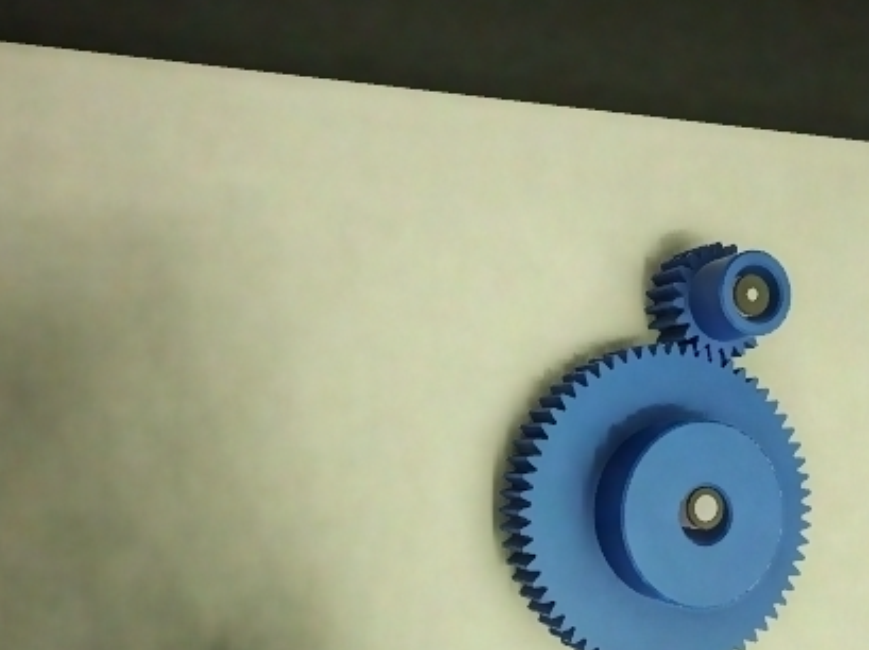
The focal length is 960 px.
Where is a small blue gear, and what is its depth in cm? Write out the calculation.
Position in the image: (706, 279)
Edge pixels: (656, 286), (786, 316)
Span in the image = √((786 - 656)² + (316 - 286)²) = 133 px
True span ≈ 2.4 cm
Distance from the camera = focal length · true span / span in the image = 960 · 2.4 / 133 = 17.3 cm
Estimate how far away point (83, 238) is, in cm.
15.3
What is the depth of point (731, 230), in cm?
19.5
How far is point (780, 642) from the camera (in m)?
0.197
